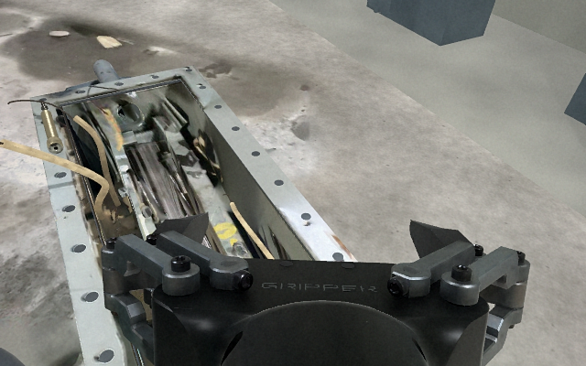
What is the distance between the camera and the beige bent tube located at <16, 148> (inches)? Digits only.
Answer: 20.5
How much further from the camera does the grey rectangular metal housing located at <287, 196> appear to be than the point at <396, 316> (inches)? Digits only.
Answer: 21.2
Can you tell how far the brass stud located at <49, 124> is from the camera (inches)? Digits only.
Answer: 28.5
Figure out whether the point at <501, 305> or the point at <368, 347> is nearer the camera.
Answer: point at <368, 347>
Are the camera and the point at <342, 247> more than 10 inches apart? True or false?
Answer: true
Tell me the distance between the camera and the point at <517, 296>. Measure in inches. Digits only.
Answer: 5.9
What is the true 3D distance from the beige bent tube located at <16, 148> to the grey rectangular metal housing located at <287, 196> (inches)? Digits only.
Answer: 14.0
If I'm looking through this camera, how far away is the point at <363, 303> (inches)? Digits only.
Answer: 4.6
